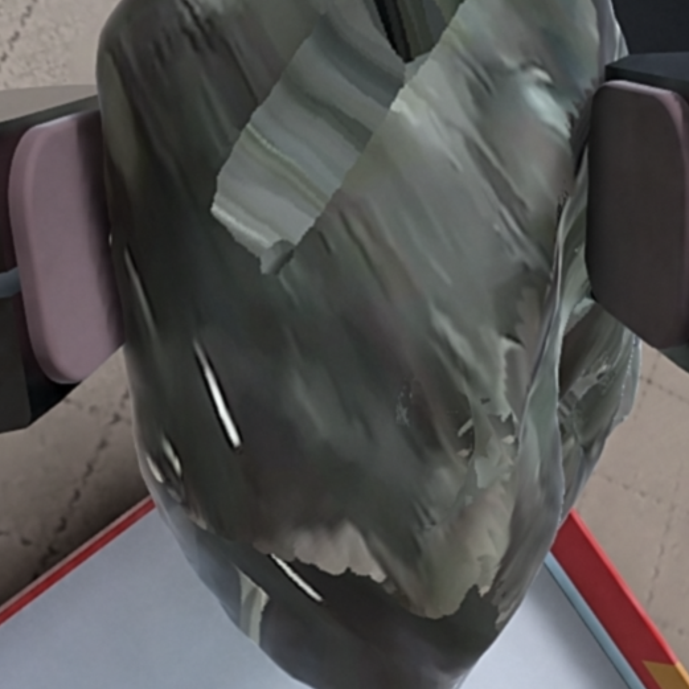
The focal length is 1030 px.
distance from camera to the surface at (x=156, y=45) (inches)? 4.3 in
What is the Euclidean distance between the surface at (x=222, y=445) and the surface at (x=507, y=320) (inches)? 1.5 in
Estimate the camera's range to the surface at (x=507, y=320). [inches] 5.1 in
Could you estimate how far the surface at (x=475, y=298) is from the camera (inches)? 5.1 in
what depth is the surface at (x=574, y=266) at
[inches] 5.5 in
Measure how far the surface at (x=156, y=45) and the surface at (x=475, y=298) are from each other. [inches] 1.9 in
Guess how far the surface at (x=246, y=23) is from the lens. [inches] 4.2 in
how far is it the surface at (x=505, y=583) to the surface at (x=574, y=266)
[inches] 1.7 in
